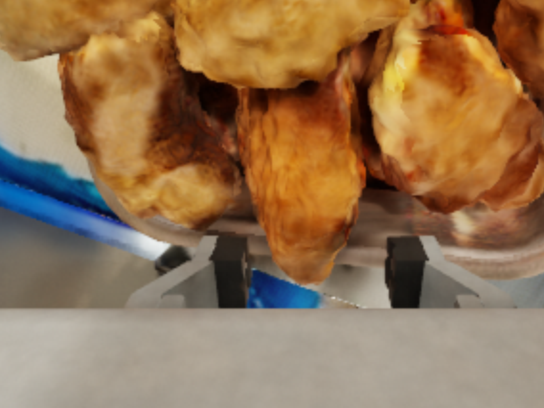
distance camera the point at [6, 366]
I need it in centimetres. Return JSON. -> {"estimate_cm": 8.7}
For the point at [426, 286] and the point at [4, 284], whose distance to the camera is larger? Return JSON. -> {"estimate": "point at [4, 284]"}
Depth reading at the orange-brown fried wing seen at [309, 198]? I need it in centimetres. Return JSON. -> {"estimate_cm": 15.7}
In this picture, how far from the camera is the point at [525, 119]? I need it in centimetres. Return JSON. -> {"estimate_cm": 13.7}
What's the camera's distance to the point at [443, 31]? I need it in centimetres. Return JSON. -> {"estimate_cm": 12.2}
i need the depth for the point at [447, 361]
I need it in centimetres. Return JSON. -> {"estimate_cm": 8.1}
